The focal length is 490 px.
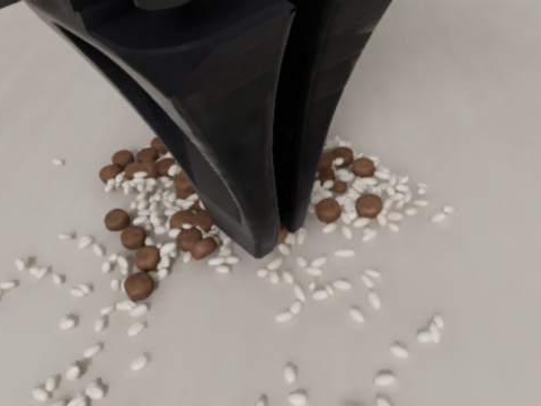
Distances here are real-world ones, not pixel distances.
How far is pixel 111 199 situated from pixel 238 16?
0.112m

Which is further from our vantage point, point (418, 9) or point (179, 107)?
point (418, 9)

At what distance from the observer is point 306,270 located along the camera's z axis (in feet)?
0.421

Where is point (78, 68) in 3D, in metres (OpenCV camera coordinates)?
(-0.095, -0.067, 0.241)

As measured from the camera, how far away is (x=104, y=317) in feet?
0.419

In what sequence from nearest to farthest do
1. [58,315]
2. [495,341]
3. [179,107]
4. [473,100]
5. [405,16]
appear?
[179,107]
[495,341]
[58,315]
[473,100]
[405,16]

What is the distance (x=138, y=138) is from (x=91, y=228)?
0.048 m

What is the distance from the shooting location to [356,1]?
8.0 centimetres

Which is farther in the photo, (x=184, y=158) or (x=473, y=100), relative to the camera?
(x=473, y=100)

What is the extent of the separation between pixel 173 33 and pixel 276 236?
0.065 metres

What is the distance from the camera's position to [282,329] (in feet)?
0.387

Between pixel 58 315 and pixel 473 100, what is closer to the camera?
pixel 58 315

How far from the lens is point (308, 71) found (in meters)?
0.088

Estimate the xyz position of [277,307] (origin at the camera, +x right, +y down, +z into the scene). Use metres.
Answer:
(0.002, 0.026, 0.123)

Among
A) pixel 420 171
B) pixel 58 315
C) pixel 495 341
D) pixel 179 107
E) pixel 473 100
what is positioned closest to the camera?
pixel 179 107

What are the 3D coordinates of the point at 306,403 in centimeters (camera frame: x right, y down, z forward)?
(0.7, 4.2, 10.4)

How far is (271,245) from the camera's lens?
0.398 feet

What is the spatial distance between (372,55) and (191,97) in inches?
6.19

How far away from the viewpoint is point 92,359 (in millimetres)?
119

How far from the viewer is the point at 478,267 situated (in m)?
0.124

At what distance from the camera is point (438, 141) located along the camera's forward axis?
161mm

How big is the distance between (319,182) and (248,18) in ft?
0.279

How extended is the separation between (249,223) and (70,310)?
59 millimetres
